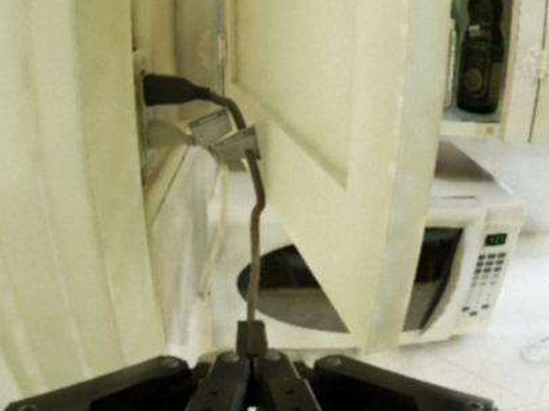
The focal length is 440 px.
**does the camera sit more than 91 cm from the dark glass bottle near (485, 38)
Write 1 for yes and 0 for no.**
0

**What's the camera depth reading for the power cord near (257, 256)?**
39.5 cm

**Range to the black plug near (168, 94)?**
35.0 cm

**How far is the power cord near (257, 256) located from the dark glass bottle near (485, 38)?**
46.7 cm

**Along the viewing direction, how far away is the beige plug near (163, 131)?**
36.5 cm

